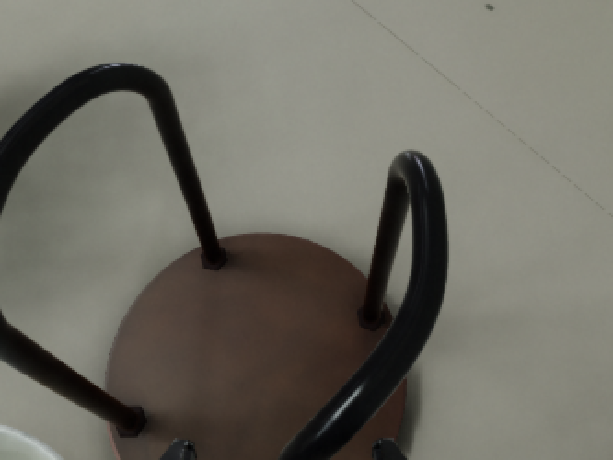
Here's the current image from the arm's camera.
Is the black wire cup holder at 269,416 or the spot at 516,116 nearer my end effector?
black wire cup holder

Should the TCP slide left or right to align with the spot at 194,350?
left

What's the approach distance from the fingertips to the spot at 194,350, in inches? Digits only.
3

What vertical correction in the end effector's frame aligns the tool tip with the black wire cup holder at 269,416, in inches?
down: 3

